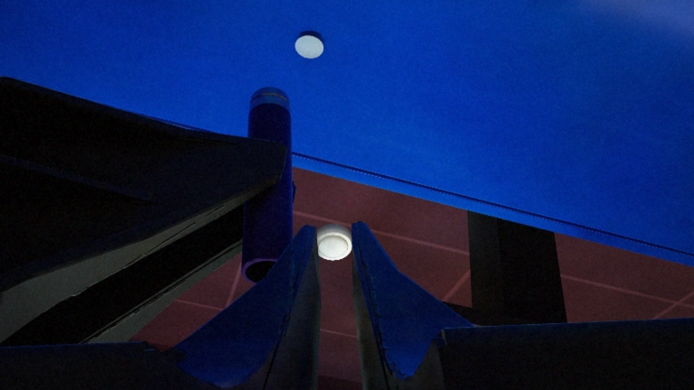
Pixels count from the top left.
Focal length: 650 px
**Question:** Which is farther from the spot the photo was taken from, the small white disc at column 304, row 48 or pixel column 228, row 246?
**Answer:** the small white disc at column 304, row 48

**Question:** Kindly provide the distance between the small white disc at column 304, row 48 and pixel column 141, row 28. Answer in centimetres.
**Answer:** 6.9 cm

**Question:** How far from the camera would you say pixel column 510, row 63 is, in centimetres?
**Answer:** 27.5 cm

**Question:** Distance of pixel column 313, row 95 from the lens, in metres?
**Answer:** 0.298 m

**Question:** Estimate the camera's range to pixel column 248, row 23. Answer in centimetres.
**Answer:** 26.9 cm

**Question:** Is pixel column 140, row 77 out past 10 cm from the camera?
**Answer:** yes

